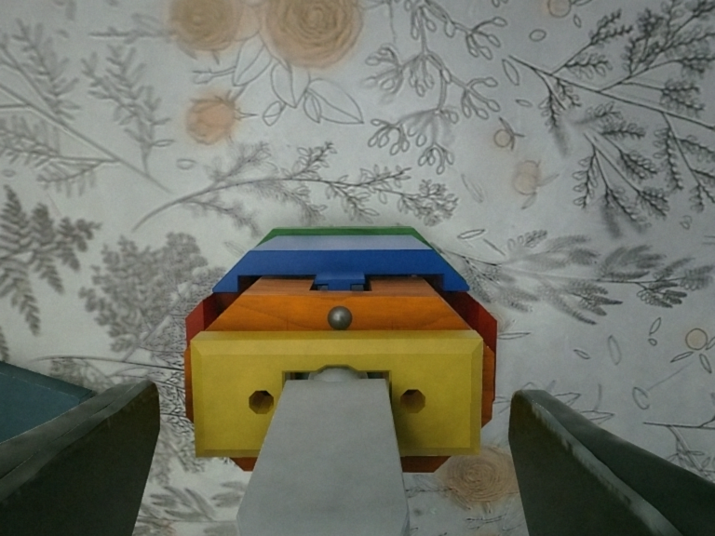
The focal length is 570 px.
Q: Is the gripper lined up with the blue panel to within 2 centimeters?
[1] No
[2] Yes
A: 1
Q: After going 5 centimeters forward, am I still short of the surface at (290, 135)?
[1] No
[2] Yes
A: 2
Q: Distance the end effector must still advance to draw even with the blue panel?
[1] 1.3 centimeters
[2] 3.8 centimeters
[3] 6.4 centimeters
[4] 2.2 centimeters
A: 2
Q: how far should the hand go to the side and up or down to be in front of the surface at (290, 135)
[1] right 2.2 centimeters, up 8.2 centimeters
[2] left 2.2 centimeters, down 8.2 centimeters
[3] left 2.2 centimeters, up 8.2 centimeters
[4] right 2.2 centimeters, down 8.2 centimeters
A: 3
Q: Please say if the surface at (594, 113) is on the left or right of the tool.
[1] left
[2] right
A: 2
Q: If we only count the gripper's forward direction, how far is the surface at (594, 113) from the fingertips?
[1] 5.8 centimeters
[2] 3.0 centimeters
[3] 11.2 centimeters
[4] 21.7 centimeters
A: 3
Q: How far am I from the surface at (551, 334), measured at the fingertips?
[1] 14.3 centimeters
[2] 7.1 centimeters
A: 1
Q: up or down in the cam view to aim at the surface at (594, 113)
[1] down
[2] up
A: 2
